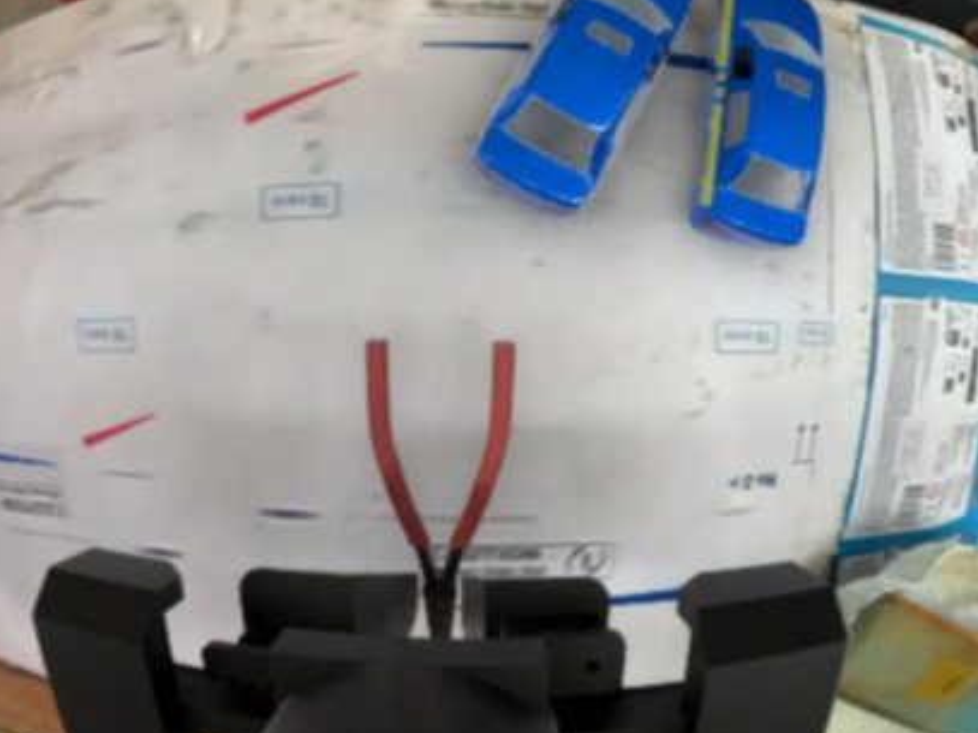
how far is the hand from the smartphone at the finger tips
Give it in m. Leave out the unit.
0.327
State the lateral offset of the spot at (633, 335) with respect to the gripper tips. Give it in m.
right 0.076
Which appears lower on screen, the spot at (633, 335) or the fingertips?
the fingertips
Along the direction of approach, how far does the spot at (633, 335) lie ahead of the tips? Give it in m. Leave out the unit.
0.037
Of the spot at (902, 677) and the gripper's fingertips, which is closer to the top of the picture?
the gripper's fingertips
